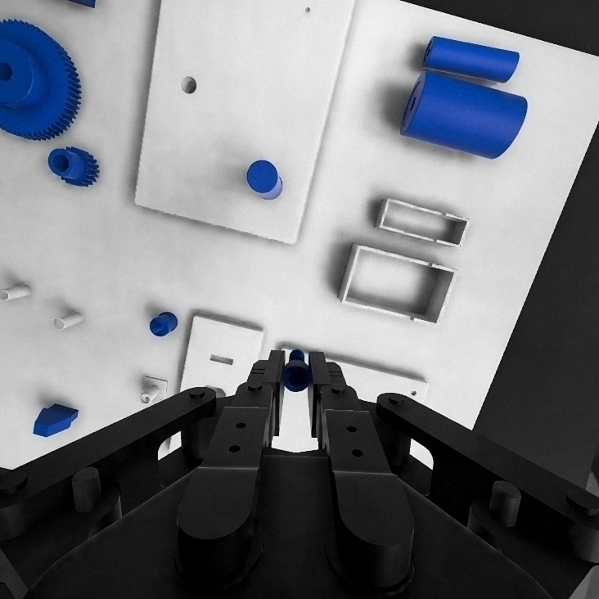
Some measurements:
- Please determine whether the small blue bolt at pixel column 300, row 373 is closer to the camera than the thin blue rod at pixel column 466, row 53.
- yep
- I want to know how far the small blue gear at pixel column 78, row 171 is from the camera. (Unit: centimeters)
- 20.0 centimeters
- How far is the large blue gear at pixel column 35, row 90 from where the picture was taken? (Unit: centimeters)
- 18.9 centimeters
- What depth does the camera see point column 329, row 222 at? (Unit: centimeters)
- 22.1 centimeters
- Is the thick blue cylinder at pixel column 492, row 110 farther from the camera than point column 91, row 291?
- nope
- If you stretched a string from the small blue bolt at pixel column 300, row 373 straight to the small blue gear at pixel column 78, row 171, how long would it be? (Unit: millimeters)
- 184 millimeters
